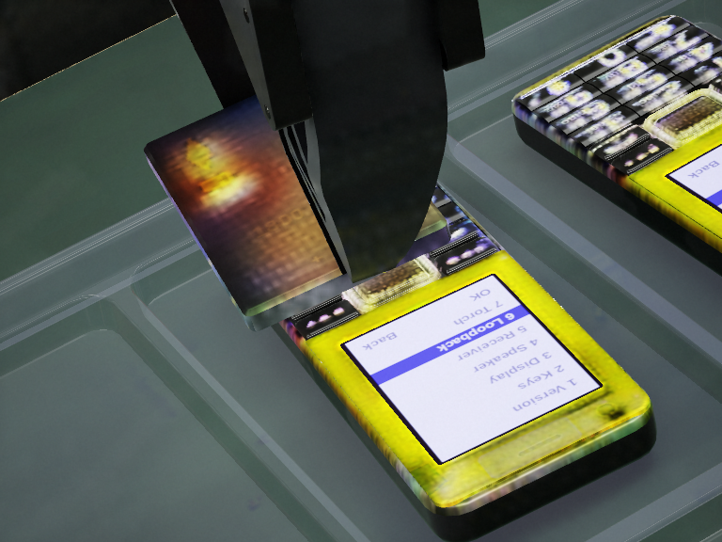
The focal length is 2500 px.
1. What is the Euclidean distance between the spot at 286,302 and the spot at 425,60? Report lengths in inches. Digits only.
2.8
2. Is the camera more than 30 inches away from the spot at 425,60?
No
3. How far does the camera sit from the spot at 627,442? Report lengths in inches. Digits only.
21.1
4. Is the spot at 286,302 further back in the scene than the spot at 2,263?
No
5. Can you tell me whether the spot at 708,34 or the spot at 408,213 is closer to the camera?
spot at 408,213
6. Say how far the spot at 408,213 is from the spot at 2,263. Report lengths in inches. Digits only.
8.9
7. Estimate the distance from the camera to the spot at 388,82. Report lengths in inches. Digits only.
17.0
